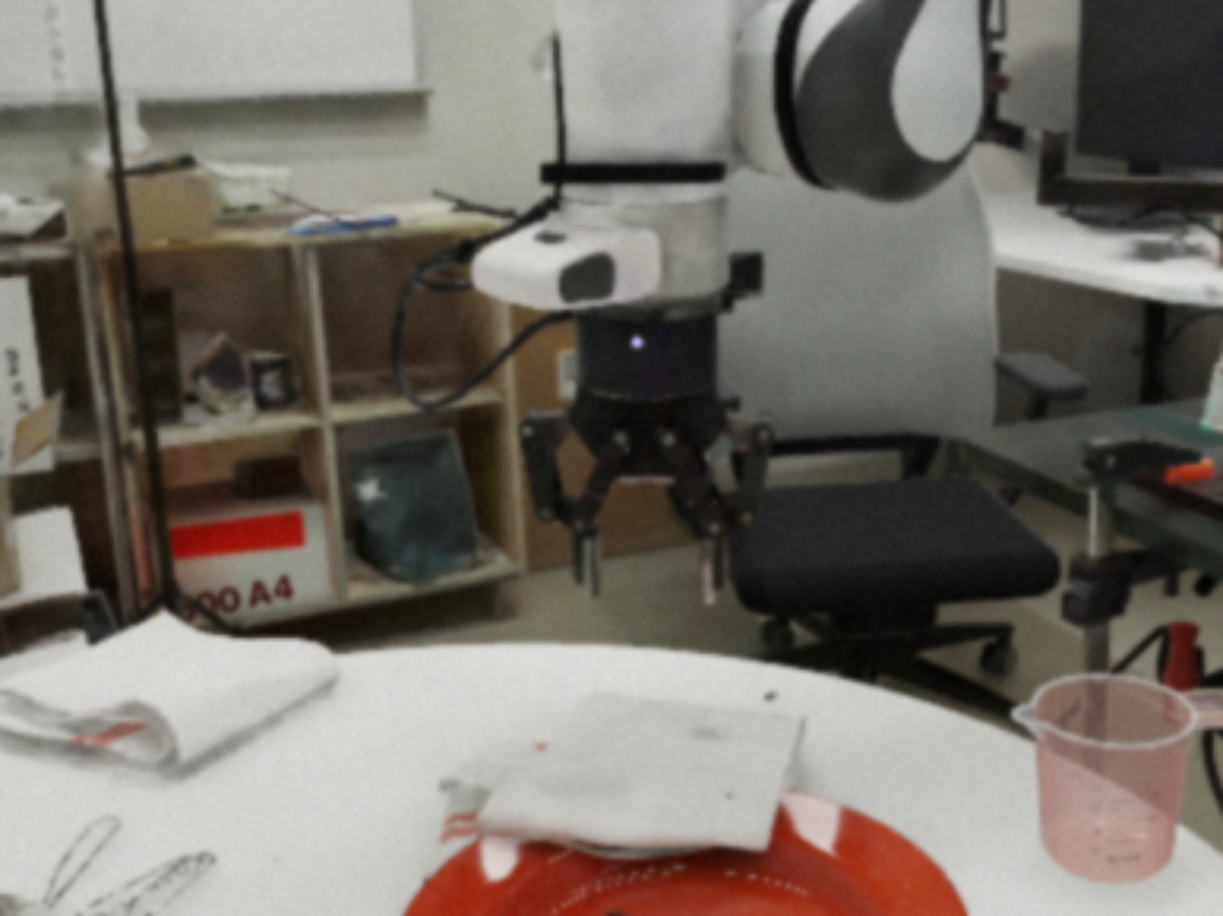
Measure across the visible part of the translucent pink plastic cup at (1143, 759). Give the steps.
Real size ≈ 9.9 cm
Edge pixels: (1124, 676), (1168, 864)
Size in the image = √((1168 − 1124)² + (864 − 676)²) = 193 px
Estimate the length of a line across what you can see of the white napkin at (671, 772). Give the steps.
Real size ≈ 19.5 cm
Edge pixels: (449, 795), (798, 760)
Size in the image = √((798 − 449)² + (795 − 760)²) = 351 px
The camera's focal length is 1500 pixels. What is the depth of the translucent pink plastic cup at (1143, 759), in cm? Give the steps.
Depth = focal length × real size ÷ size in the image = 1500 × 9.9 ÷ 193 = 76.9 cm
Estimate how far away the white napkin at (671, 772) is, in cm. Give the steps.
Depth = focal length × real size ÷ size in the image = 1500 × 19.5 ÷ 351 = 83.3 cm
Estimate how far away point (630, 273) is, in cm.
72.9
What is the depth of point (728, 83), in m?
0.746
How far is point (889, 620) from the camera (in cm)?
230.3
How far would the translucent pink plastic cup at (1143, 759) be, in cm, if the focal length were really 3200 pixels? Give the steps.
Depth = focal length × real size ÷ size in the image = 3200 × 9.9 ÷ 193 = 164.1 cm
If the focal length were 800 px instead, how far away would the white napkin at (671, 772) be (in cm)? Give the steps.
Depth = focal length × real size ÷ size in the image = 800 × 19.5 ÷ 351 = 44.4 cm
